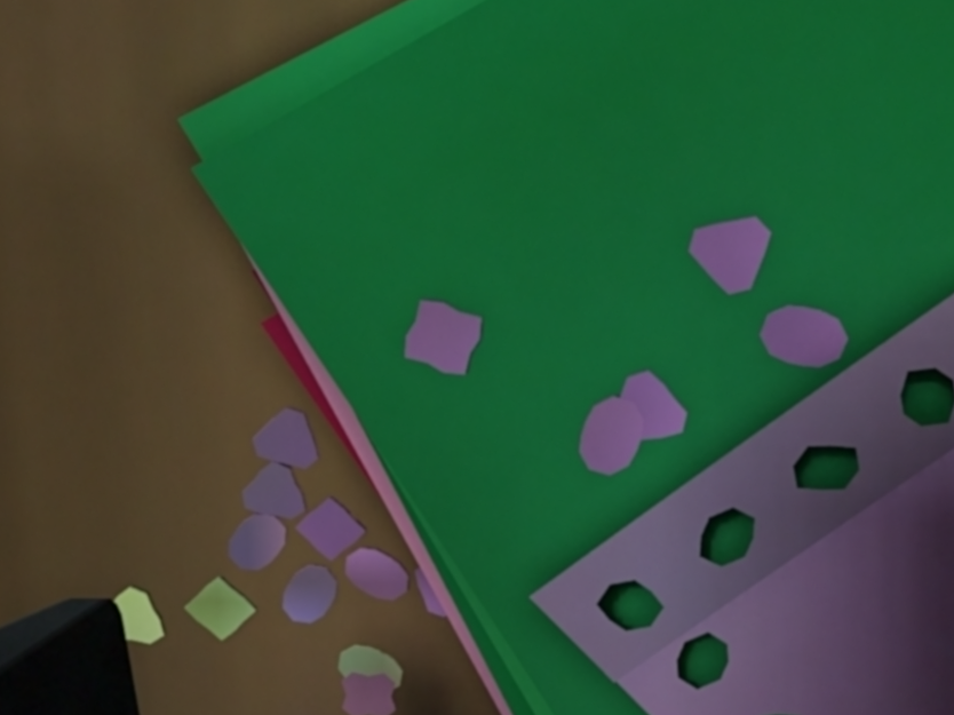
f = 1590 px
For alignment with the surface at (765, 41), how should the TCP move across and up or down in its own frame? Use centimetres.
right 1.4cm / up 2.6cm
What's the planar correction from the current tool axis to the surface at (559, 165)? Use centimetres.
left 0.2cm / up 1.7cm
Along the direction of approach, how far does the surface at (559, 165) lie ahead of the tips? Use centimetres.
4.5cm
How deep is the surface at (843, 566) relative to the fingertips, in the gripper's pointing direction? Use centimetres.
3.8cm
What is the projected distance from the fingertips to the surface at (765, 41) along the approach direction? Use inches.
1.8in
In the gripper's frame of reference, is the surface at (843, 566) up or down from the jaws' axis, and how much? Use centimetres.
down 1.6cm
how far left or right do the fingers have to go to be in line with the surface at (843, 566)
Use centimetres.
right 2.1cm
